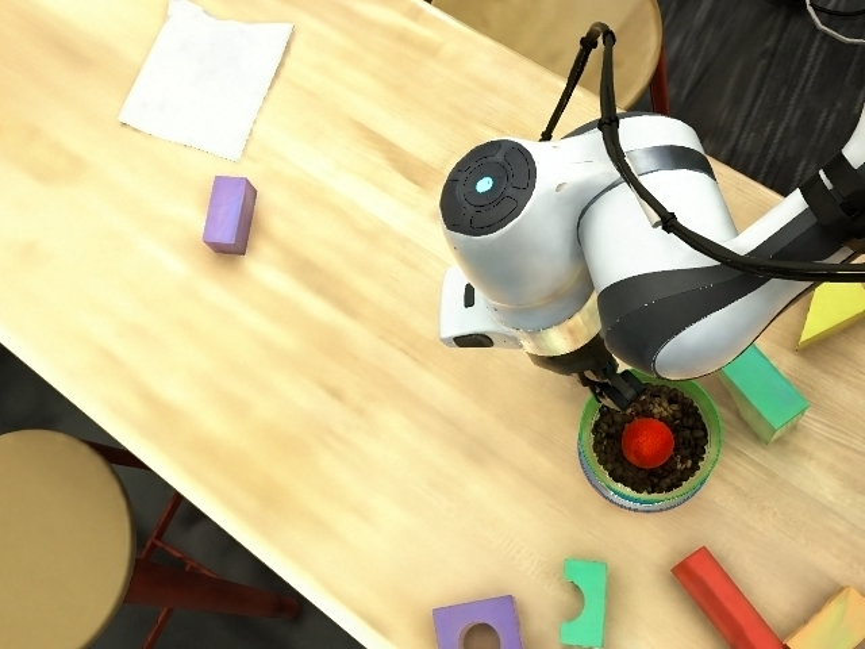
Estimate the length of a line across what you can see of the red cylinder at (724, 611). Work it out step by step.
True size ≈ 3.7 cm
Endpoints: (711, 622), (744, 595)
Size in the image = √((744 − 711)² + (622 − 595)²) = 43 px
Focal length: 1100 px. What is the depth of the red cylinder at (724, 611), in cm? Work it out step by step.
Distance from the camera = focal length × true size ÷ size in the image = 1100 × 3.7 ÷ 43 = 94.7 cm
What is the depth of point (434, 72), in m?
1.210
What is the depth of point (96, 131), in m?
1.297
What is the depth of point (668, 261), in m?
0.656
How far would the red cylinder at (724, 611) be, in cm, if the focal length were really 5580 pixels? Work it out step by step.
Distance from the camera = focal length × true size ÷ size in the image = 5580 × 3.7 ÷ 43 = 480.1 cm
